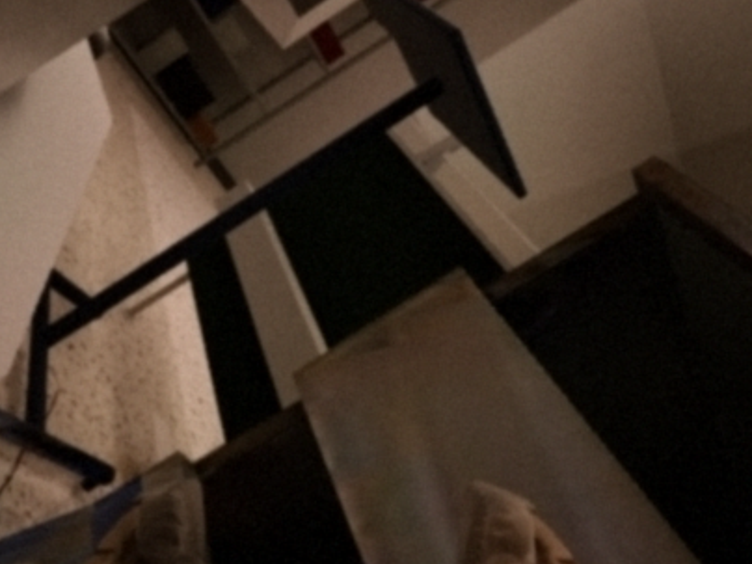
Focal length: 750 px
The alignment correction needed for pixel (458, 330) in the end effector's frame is 8 cm right and 4 cm down.
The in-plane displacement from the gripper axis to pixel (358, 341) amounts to 2 cm right and 5 cm down.
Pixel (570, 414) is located 24 cm from the end effector's fingertips.
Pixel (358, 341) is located 32 cm from the end effector's fingertips.
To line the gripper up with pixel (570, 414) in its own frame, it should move 13 cm right and 6 cm down.
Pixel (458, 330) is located 30 cm from the end effector's fingertips.
